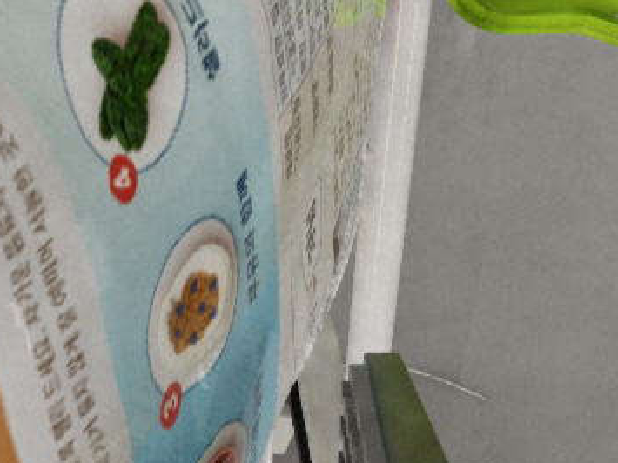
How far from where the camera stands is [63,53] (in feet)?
0.51

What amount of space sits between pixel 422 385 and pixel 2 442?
1.82m

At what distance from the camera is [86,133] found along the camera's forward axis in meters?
0.16

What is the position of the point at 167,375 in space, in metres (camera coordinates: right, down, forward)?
(-0.017, 0.017, 0.181)

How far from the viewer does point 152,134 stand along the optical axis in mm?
168

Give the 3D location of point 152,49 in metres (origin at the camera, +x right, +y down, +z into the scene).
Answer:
(-0.018, -0.021, 0.167)

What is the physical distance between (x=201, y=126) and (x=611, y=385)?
1.90 m

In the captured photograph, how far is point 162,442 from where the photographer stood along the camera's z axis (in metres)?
0.18

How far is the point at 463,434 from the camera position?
2046mm

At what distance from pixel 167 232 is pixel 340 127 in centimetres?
6.7

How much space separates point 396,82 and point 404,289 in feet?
4.81

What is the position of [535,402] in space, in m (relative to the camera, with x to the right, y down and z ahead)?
(0.301, 0.229, 2.018)

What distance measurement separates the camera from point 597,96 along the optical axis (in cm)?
163.1

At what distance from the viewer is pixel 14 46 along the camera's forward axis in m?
0.15

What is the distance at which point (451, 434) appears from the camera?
2.04 meters

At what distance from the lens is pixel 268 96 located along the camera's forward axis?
19.2 centimetres

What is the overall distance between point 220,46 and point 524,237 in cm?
161.9
